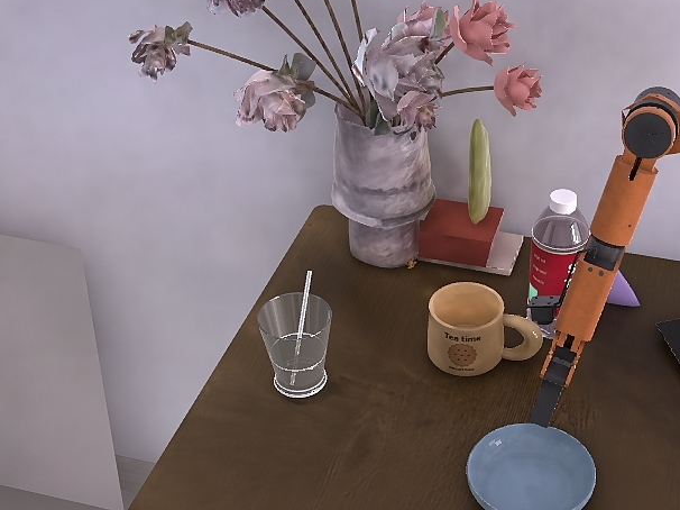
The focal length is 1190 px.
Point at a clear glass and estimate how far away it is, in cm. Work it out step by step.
Pixel: (309, 371)
Endpoints: (294, 292), (294, 397)
Size in the image = 397 − 292 = 105 px
True size ≈ 12.3 cm
Distance from the camera = focal length × true size / size in the image = 1190 × 12.3 / 105 = 139.4 cm
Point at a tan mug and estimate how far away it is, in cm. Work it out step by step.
Pixel: (474, 317)
Endpoints: (427, 329), (539, 329)
Size in the image = 539 − 427 = 112 px
True size ≈ 13.2 cm
Distance from the camera = focal length × true size / size in the image = 1190 × 13.2 / 112 = 140.2 cm
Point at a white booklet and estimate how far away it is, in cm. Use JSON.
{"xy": [502, 264], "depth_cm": 157.6}
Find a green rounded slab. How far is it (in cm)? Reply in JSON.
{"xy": [476, 183], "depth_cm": 147.6}
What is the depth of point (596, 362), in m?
1.438
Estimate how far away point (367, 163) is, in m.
1.481
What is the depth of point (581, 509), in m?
1.254
